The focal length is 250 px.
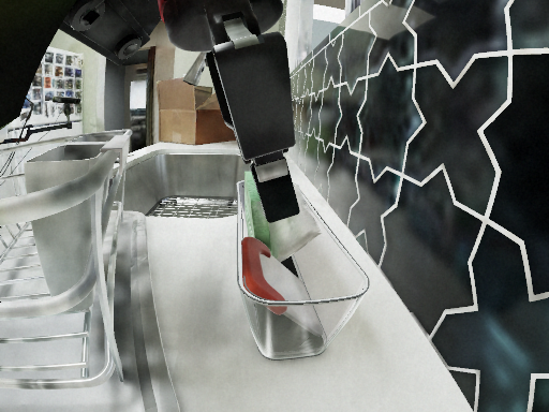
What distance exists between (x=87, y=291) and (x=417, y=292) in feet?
0.738

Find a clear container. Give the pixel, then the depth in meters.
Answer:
(286,330), 0.124 meters

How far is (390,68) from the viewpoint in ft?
0.718

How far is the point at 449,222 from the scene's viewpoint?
14.9 cm

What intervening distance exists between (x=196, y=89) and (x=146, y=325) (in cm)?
146.3

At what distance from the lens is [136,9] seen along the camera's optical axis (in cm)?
11.4

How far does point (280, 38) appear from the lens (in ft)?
0.254

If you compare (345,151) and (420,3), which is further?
(345,151)

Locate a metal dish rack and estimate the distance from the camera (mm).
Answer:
(42, 206), 48 mm

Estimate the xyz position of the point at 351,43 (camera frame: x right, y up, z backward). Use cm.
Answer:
(11.8, 25.0, -31.5)

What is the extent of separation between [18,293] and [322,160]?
20.51 inches

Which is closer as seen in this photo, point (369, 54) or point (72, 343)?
point (72, 343)

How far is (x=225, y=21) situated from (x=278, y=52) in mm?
42

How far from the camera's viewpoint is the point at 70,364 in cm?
8.1

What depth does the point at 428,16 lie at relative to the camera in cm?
14.2

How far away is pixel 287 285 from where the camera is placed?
0.587 ft

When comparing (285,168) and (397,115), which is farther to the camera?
(397,115)

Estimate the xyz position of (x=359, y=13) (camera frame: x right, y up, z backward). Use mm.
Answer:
(123, 279, -271)

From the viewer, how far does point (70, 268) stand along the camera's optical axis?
101 mm
